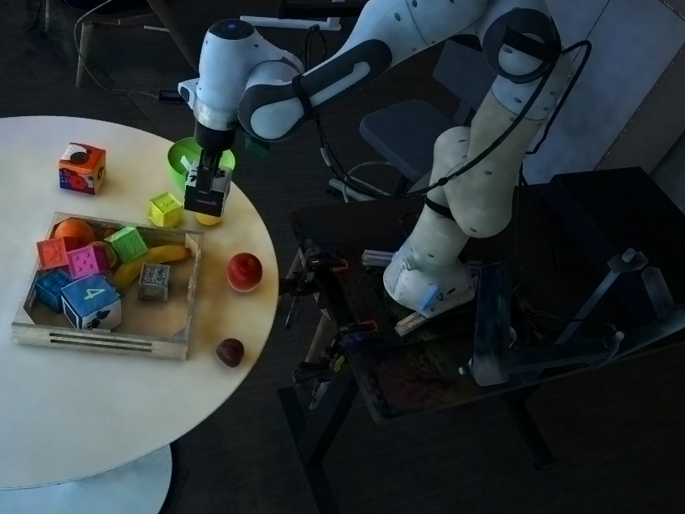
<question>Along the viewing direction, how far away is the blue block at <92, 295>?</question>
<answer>114 cm</answer>
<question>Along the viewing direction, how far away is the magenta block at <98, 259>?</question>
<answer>118 cm</answer>
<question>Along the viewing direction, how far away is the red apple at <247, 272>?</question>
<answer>128 cm</answer>
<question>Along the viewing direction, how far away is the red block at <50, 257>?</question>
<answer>118 cm</answer>
